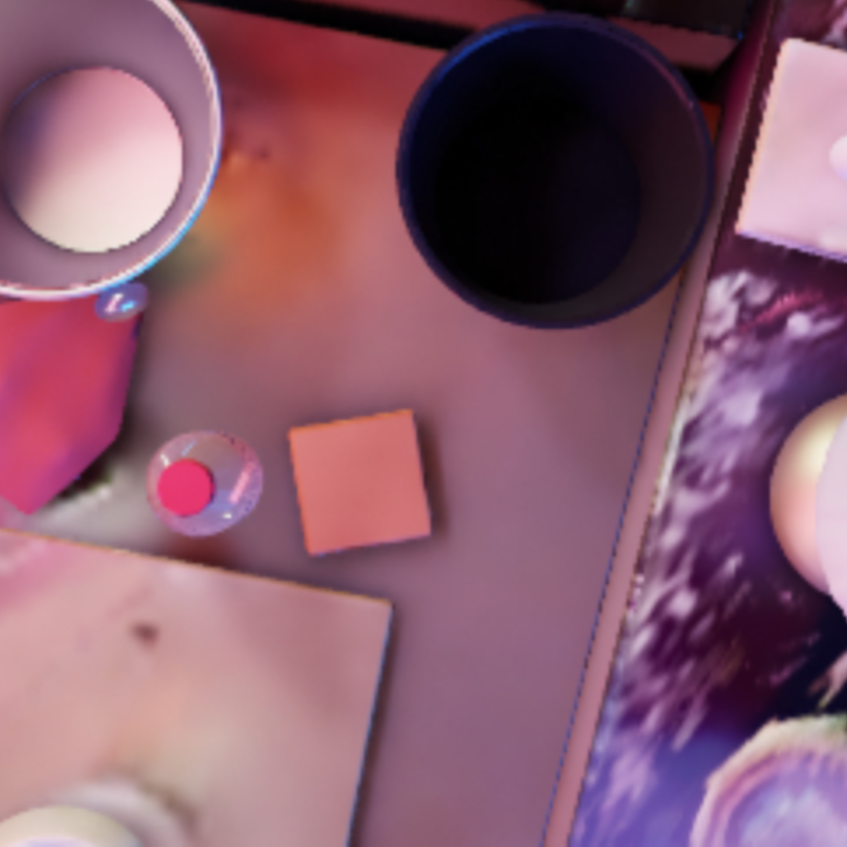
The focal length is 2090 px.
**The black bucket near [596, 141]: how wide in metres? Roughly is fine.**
0.2

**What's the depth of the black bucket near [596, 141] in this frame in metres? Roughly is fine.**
1.3

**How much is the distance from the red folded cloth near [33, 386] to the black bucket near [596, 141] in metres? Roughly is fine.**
0.4

